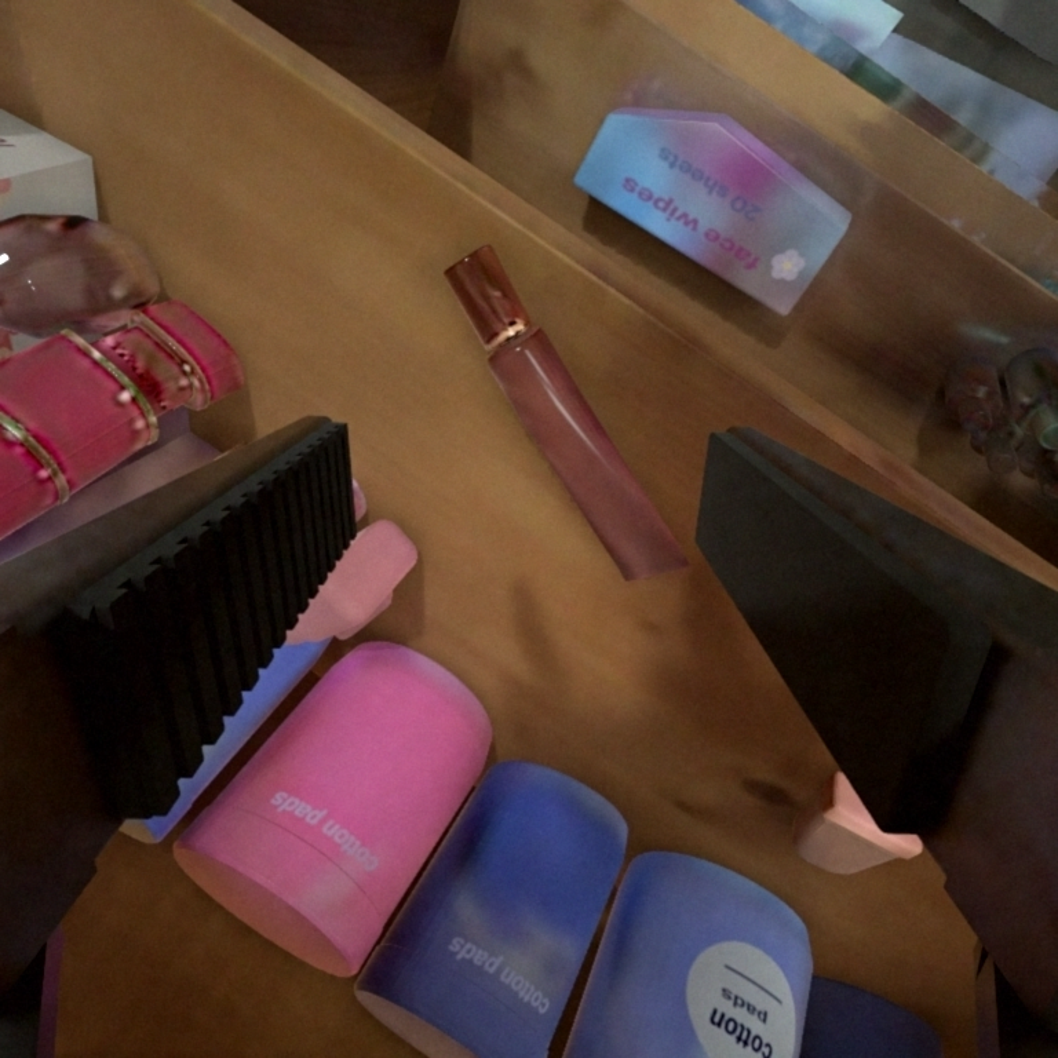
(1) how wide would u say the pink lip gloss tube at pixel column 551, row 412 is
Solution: 0.020 metres
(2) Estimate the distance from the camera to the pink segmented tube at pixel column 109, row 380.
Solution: 0.205 metres
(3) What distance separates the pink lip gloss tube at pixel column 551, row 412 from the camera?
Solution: 0.177 metres
